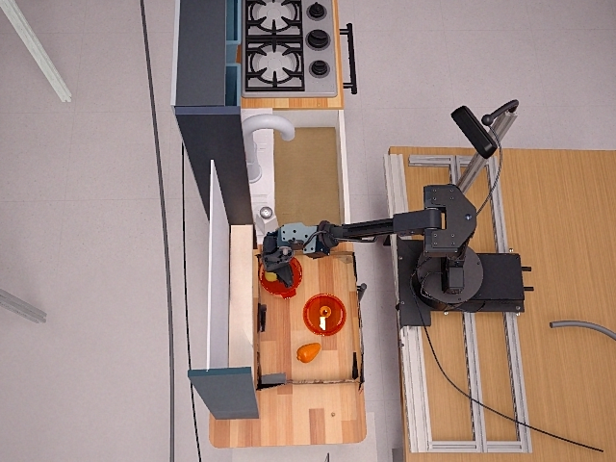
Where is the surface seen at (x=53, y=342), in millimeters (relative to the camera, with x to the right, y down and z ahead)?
(-702, 306, 1701)

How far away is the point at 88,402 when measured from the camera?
5.408ft

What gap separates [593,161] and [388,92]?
2.647 ft

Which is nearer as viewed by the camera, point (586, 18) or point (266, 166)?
point (266, 166)

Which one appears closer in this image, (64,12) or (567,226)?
(567,226)

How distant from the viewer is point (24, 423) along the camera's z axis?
162.4 cm

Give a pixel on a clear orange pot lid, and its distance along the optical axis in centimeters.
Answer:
(325,320), 119.5 centimeters

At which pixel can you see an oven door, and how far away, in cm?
[354,85], 146.9 cm

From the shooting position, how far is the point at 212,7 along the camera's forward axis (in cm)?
82.3

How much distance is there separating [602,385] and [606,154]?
0.51 metres

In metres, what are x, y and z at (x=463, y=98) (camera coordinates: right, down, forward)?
(0.510, -0.434, 2.024)

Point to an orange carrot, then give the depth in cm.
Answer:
(305, 350), 115.6 cm

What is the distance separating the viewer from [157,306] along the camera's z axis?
1746 mm

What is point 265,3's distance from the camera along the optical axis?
1.44 meters

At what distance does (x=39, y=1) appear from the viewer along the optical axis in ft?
6.89

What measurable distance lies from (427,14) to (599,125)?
682 millimetres

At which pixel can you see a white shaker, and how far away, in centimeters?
[263, 217], 120.6 centimeters

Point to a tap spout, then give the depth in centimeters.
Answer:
(252, 125), 111.4 centimeters

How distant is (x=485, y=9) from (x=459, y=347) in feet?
4.65

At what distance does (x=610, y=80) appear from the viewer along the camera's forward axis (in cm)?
207.0

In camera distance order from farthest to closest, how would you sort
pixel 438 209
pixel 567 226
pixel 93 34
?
pixel 93 34 > pixel 567 226 > pixel 438 209

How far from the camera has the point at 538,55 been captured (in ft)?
6.88
